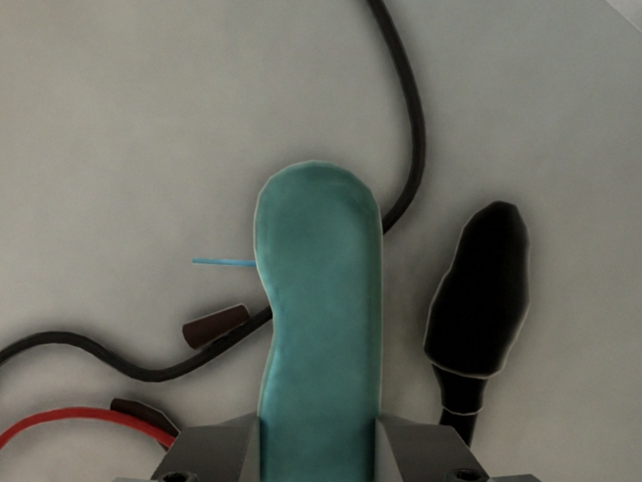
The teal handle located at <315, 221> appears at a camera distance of 107 millimeters.
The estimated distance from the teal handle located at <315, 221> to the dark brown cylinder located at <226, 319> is 46 millimeters.
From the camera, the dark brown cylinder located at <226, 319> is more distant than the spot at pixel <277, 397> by 27 millimeters.
